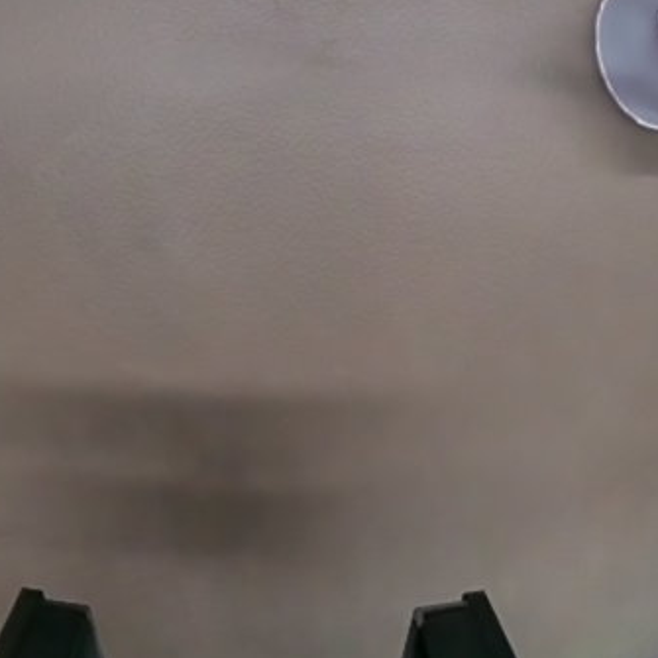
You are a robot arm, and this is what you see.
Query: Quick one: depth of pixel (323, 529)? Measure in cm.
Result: 28.1
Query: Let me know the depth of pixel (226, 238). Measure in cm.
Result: 23.5
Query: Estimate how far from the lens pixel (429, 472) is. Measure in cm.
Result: 27.9
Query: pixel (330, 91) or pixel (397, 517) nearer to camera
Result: pixel (330, 91)
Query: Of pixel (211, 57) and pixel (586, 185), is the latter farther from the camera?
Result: yes
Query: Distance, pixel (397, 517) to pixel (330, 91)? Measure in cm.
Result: 21.1
